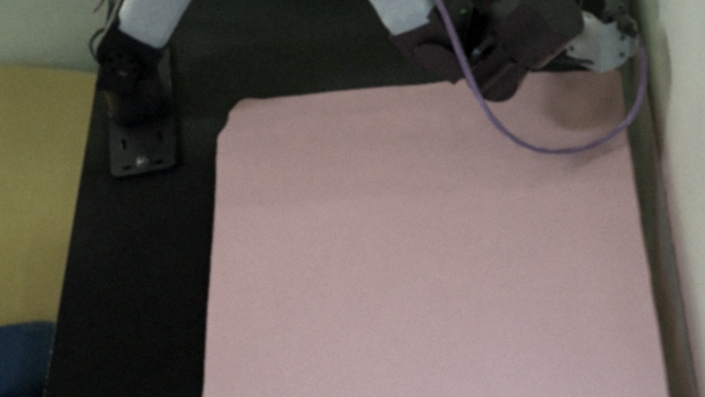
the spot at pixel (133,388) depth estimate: 1.32 m
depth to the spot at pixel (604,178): 1.41 m
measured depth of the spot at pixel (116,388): 1.33 m
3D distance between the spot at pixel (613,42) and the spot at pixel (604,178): 0.14 m
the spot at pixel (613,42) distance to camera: 1.42 m
